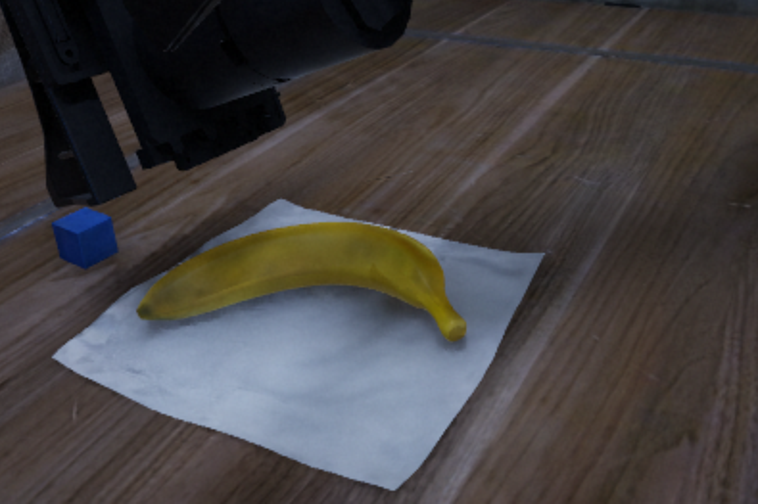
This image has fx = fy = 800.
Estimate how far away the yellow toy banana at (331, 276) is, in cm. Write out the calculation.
Real span ≈ 14.1 cm
Edge pixels: (178, 266), (444, 284)
Span in the image = √((444 − 178)² + (284 − 266)²) = 267 px
Distance = focal length × real span / span in the image = 800 × 14.1 / 267 = 42.2 cm
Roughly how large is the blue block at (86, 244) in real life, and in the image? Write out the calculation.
Real span ≈ 3.8 cm
Edge pixels: (78, 210), (92, 266)
Span in the image = √((92 − 78)² + (266 − 210)²) = 58 px
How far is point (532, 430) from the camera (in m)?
0.351
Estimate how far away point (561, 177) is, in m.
0.580
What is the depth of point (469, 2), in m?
1.076
